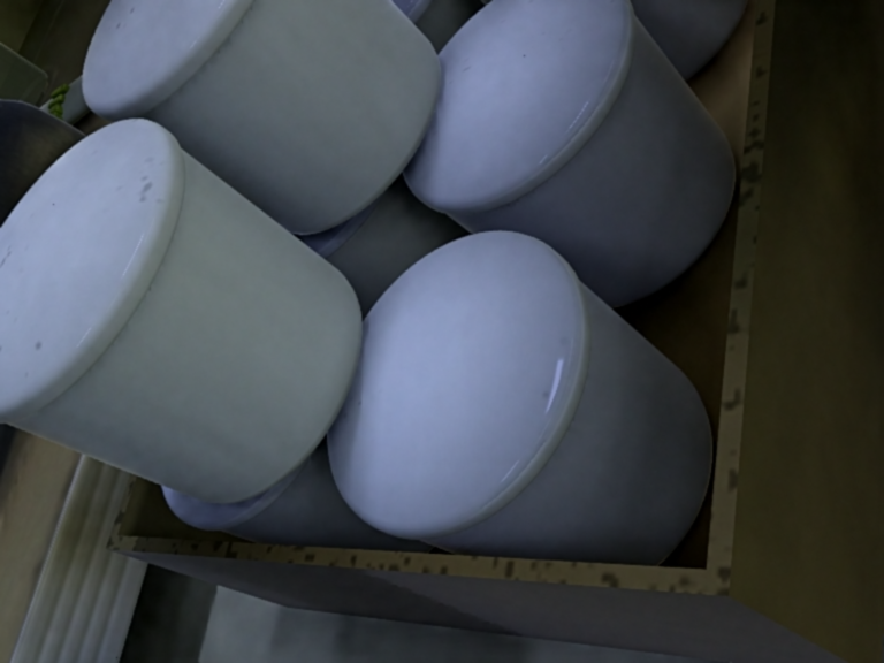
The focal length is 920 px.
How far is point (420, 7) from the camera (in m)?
0.369
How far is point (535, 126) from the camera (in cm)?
27.5
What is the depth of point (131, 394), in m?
0.233
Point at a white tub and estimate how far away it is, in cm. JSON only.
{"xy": [205, 397], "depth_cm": 24.4}
